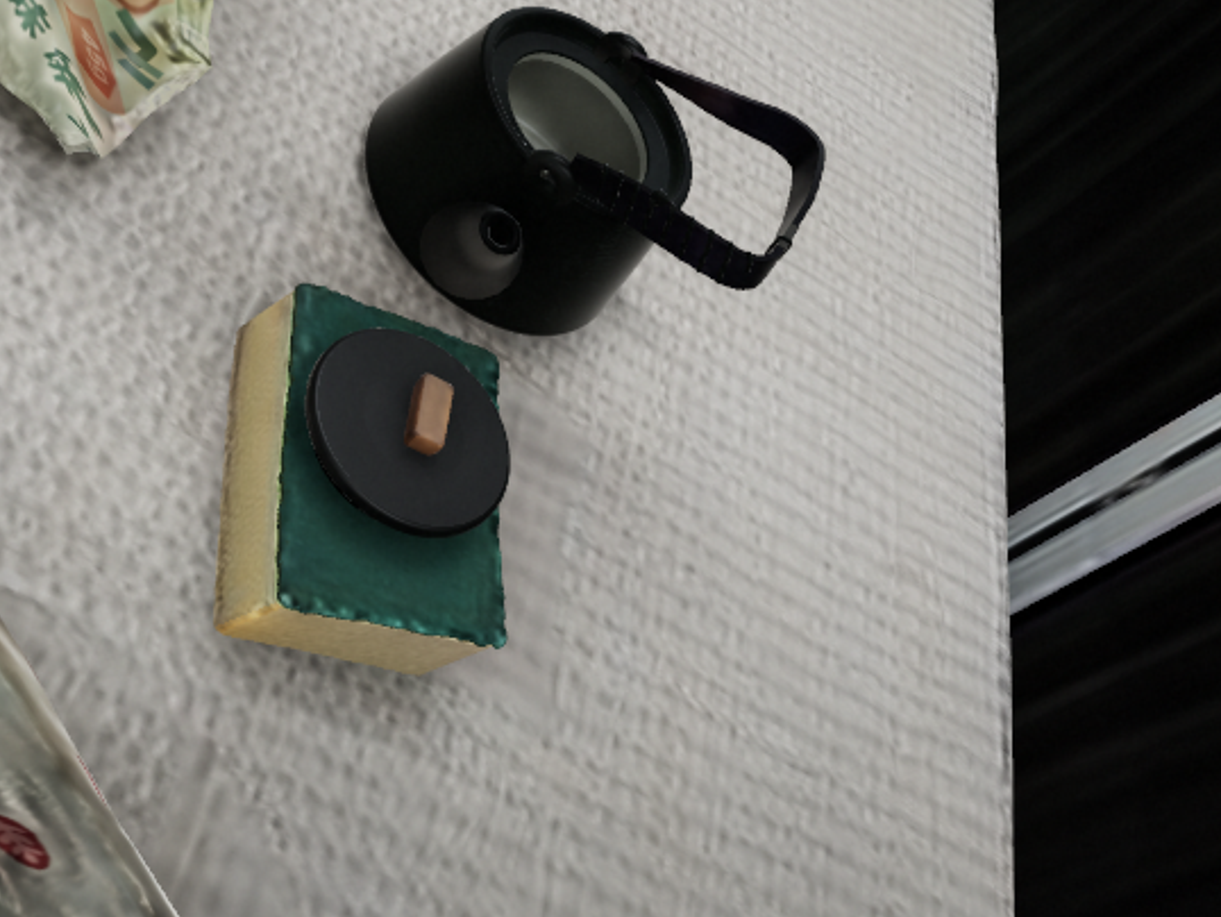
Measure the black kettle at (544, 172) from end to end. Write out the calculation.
True size ≈ 12.8 cm
Edges: (388, 95), (762, 279)
Apparent size = √((762 - 388)² + (279 - 95)²) = 417 px
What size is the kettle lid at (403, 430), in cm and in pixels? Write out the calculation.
True size ≈ 5.9 cm
Edges: (324, 351), (489, 517)
Apparent size = √((489 - 324)² + (517 - 351)²) = 234 px
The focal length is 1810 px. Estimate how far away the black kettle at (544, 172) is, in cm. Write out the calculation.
Distance = focal length × true size / apparent size = 1810 × 12.8 / 417 = 55.6 cm
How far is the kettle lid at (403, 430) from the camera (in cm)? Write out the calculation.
Distance = focal length × true size / apparent size = 1810 × 5.9 / 234 = 45.6 cm
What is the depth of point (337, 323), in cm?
47.7
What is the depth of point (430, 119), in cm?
53.2
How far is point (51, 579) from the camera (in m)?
0.420
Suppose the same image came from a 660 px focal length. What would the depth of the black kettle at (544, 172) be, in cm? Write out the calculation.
Distance = focal length × true size / apparent size = 660 × 12.8 / 417 = 20.3 cm
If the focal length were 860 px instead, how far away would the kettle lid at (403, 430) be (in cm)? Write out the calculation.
Distance = focal length × true size / apparent size = 860 × 5.9 / 234 = 21.7 cm
